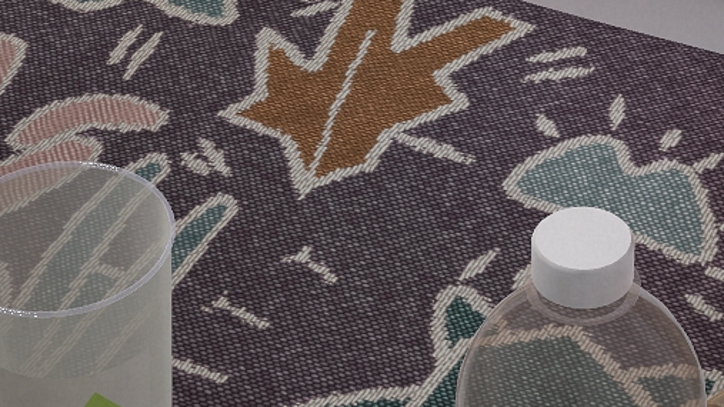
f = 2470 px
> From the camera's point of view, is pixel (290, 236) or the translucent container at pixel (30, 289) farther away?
pixel (290, 236)
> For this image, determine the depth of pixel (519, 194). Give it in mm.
about 1138 mm
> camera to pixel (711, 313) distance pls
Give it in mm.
about 1072 mm
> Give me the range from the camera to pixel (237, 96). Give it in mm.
about 1204 mm
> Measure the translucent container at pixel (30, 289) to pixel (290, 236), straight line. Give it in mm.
about 190 mm
